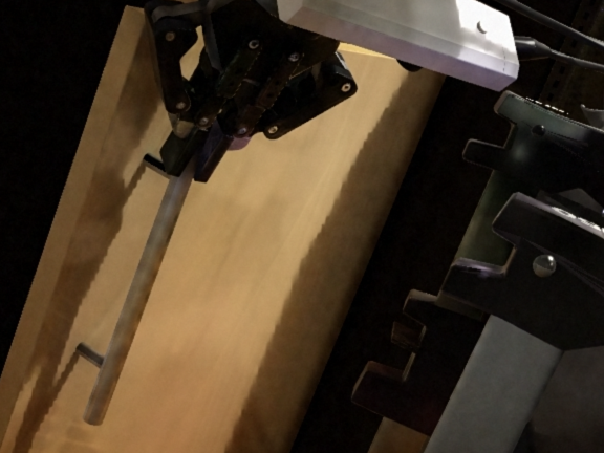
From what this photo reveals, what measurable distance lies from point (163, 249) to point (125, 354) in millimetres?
72

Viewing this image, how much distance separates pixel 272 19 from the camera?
696 millimetres

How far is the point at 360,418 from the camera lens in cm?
109.6

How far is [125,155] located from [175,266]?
121mm

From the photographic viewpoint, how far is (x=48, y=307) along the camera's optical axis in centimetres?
76.5

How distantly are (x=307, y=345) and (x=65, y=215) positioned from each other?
37.1 centimetres

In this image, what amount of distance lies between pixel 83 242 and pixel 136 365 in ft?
0.458

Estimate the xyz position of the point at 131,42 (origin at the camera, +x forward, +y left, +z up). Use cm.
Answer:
(72.4, 9.3, 10.1)

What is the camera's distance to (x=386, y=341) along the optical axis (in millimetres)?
1086

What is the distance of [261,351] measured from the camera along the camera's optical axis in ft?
3.335

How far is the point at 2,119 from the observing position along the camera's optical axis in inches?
55.54

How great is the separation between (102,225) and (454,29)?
25.4cm

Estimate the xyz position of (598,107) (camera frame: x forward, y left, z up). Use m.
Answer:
(0.978, -0.221, 0.088)

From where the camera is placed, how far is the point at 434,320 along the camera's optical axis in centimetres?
50.8

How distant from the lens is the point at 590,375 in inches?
14.05

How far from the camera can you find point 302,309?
1.042m

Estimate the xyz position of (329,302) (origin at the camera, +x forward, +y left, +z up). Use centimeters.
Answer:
(107.8, -2.3, -6.3)

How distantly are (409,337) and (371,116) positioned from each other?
492mm
